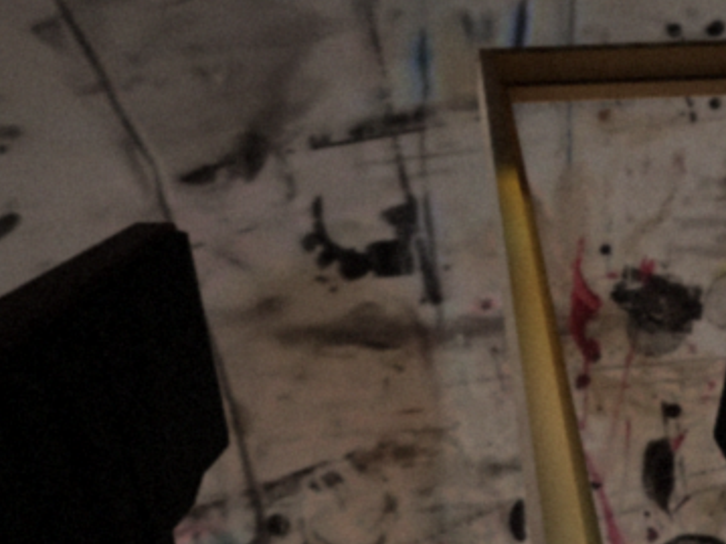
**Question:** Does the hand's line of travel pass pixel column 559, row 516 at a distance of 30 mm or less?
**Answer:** no

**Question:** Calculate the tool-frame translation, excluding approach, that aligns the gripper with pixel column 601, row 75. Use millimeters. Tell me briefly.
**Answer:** Go 57 mm to the right and 11 mm up.

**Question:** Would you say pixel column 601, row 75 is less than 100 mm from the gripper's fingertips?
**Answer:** no

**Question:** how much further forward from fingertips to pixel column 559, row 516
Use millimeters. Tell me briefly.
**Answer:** Estimated 16 mm.

